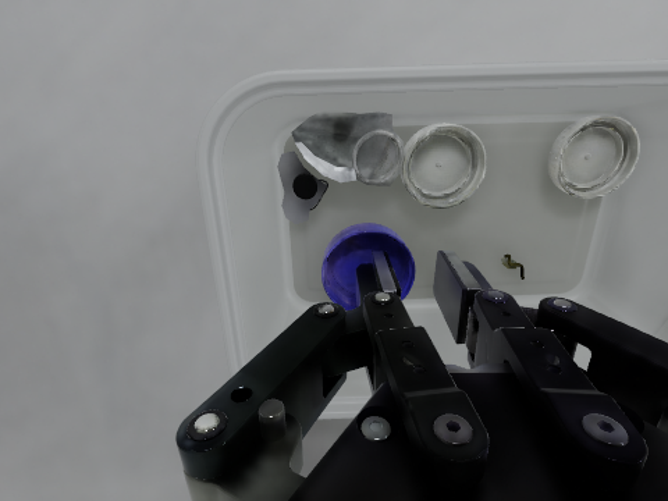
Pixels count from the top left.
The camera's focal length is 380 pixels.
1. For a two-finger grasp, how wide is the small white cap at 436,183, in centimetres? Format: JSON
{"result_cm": 3.3}
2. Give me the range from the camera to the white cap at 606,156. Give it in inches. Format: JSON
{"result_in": 6.1}
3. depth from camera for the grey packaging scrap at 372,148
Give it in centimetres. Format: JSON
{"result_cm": 14.1}
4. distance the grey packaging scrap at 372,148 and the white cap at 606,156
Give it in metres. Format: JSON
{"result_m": 0.097}
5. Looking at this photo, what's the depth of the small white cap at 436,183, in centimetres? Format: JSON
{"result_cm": 15.8}
